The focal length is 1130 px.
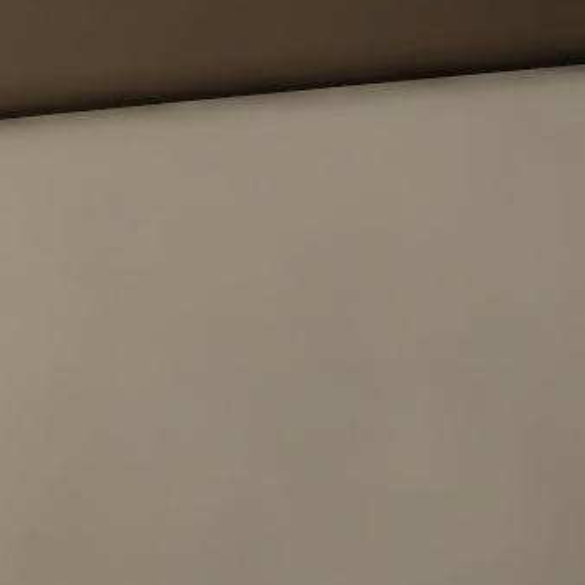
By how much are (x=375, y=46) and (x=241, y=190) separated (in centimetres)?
3.3

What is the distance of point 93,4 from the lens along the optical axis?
19.3 cm

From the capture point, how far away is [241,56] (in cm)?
18.6

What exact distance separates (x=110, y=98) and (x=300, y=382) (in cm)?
5.9

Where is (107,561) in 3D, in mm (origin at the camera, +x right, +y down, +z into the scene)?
(-26, 38, 165)

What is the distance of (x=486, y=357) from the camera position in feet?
0.544

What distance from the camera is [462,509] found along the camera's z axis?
0.159 meters

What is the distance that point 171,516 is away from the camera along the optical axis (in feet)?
0.543

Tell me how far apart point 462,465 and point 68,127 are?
0.282 feet

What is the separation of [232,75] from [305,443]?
62mm

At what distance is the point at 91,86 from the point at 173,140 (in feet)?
0.055

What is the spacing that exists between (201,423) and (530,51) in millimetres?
79

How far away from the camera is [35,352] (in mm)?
178

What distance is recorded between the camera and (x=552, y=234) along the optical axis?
171 mm

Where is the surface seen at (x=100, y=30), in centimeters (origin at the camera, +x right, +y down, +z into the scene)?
(-3.3, -4.4, 19.1)

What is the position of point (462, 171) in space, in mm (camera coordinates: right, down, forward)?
(27, -19, 177)

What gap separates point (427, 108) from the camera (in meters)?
0.182

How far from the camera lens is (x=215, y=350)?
173 millimetres
